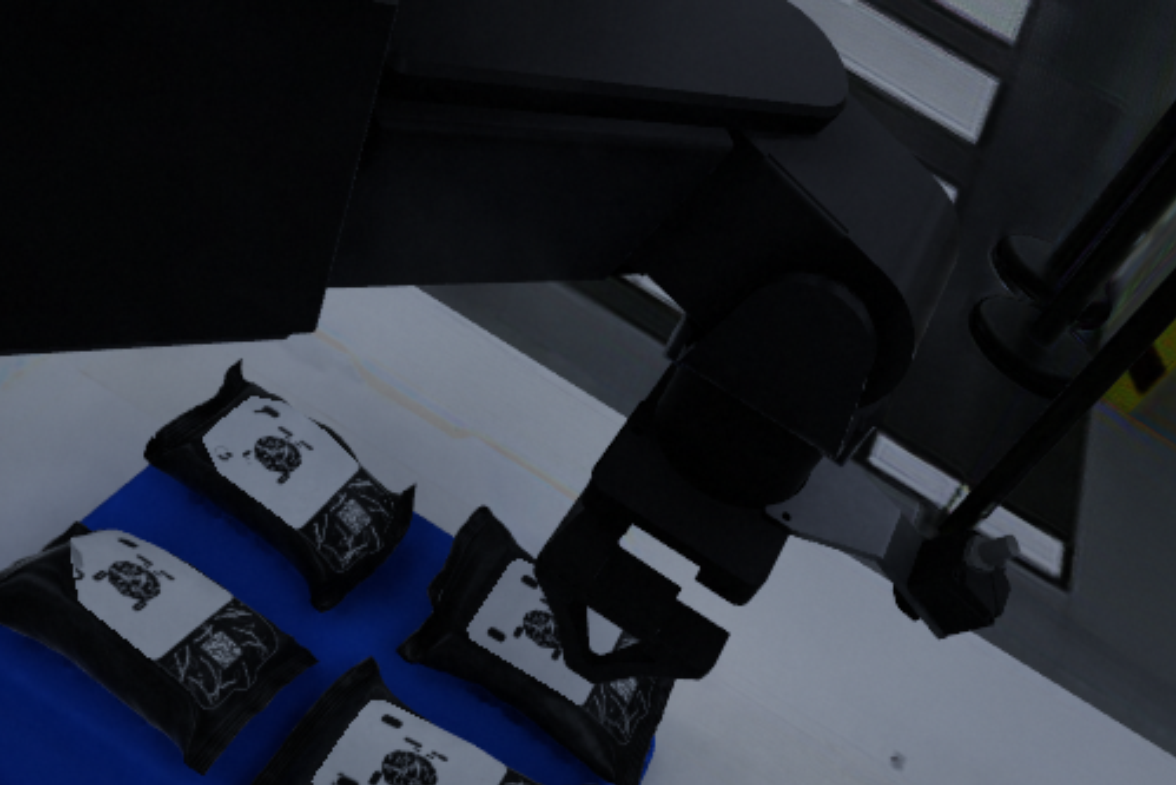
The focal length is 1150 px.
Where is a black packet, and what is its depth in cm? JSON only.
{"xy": [126, 642], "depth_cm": 45.3}
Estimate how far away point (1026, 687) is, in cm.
80.0
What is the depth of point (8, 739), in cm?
48.5
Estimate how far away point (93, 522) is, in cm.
52.8
